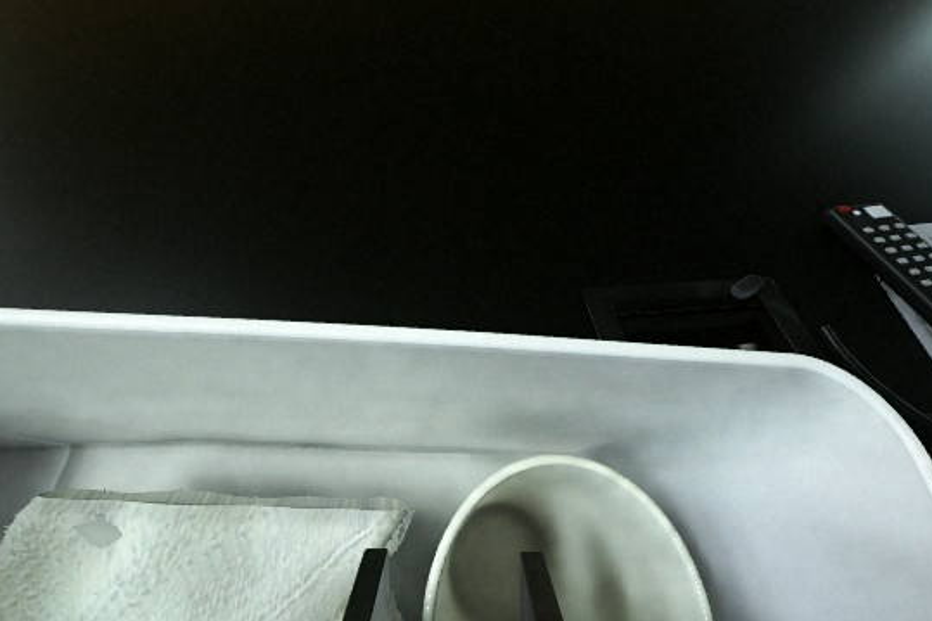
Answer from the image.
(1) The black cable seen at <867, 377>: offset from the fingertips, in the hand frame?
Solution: 257 mm right; 24 mm up; 145 mm forward
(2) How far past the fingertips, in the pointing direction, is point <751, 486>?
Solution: 12 mm
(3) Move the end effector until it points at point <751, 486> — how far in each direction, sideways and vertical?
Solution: 95 mm right; 23 mm up
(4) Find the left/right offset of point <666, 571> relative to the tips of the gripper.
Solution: 67 mm right
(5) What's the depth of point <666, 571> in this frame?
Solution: 139 mm
